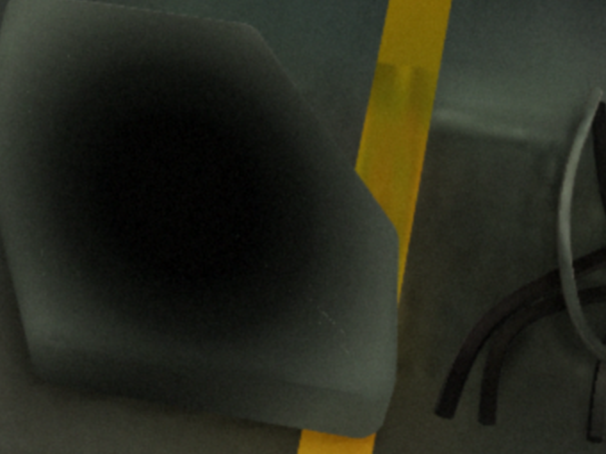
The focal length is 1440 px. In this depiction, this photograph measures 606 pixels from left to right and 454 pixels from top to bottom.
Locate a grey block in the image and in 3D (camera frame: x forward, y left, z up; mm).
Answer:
(209, 228), at (772, 50, -1)

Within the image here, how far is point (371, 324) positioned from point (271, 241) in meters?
0.071

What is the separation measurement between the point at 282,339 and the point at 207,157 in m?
0.117

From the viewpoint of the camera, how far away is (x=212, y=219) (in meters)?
0.775

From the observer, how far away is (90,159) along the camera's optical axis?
0.789m

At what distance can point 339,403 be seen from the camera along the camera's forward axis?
2.451ft

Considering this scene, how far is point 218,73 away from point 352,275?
148 mm

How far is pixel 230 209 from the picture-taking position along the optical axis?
77.9cm

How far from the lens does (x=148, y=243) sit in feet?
2.511

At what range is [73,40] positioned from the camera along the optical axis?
82.9cm

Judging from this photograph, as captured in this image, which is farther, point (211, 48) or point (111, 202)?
point (211, 48)

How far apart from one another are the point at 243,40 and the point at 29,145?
14.1cm

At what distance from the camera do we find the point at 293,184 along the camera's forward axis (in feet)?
2.592

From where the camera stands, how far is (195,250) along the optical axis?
30.13 inches

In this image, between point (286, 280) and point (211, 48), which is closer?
point (286, 280)

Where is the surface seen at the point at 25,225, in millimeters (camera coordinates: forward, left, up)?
(766, 149, 1)

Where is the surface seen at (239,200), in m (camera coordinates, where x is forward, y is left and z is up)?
(0.783, 0.034, 0.015)
